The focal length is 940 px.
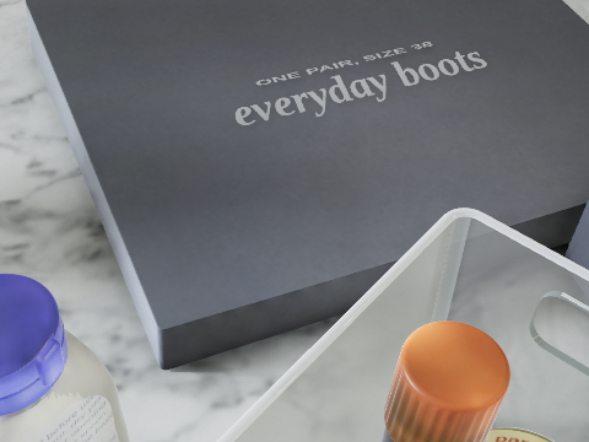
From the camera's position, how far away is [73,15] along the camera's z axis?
542 mm

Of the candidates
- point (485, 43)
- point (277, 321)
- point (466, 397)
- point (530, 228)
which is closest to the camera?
point (466, 397)

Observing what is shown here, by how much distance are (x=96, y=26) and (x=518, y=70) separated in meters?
0.239

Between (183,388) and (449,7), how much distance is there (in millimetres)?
290

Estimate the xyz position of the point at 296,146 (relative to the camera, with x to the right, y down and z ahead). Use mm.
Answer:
(1, -37, 473)

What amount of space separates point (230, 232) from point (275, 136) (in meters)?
0.070

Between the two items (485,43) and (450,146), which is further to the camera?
(485,43)

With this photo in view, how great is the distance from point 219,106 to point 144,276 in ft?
0.397

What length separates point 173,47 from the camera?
20.68 inches

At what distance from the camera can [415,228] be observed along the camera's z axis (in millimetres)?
437

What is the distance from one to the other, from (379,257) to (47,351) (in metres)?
0.198

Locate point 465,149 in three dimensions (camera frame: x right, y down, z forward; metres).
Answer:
(0.086, -0.036, 0.478)

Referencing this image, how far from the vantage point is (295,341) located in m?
0.431

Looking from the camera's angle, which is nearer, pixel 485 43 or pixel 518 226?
pixel 518 226

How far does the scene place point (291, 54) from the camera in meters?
0.526

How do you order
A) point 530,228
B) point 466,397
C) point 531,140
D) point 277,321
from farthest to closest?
point 531,140 → point 530,228 → point 277,321 → point 466,397

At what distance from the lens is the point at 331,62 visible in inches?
20.58

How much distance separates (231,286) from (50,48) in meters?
0.199

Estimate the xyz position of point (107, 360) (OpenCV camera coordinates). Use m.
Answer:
(-0.084, 0.062, 0.419)

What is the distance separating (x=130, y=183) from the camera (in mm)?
449

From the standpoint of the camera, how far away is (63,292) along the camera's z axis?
1.459ft

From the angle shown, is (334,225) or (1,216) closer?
(334,225)

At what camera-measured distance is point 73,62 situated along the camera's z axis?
51.2 cm
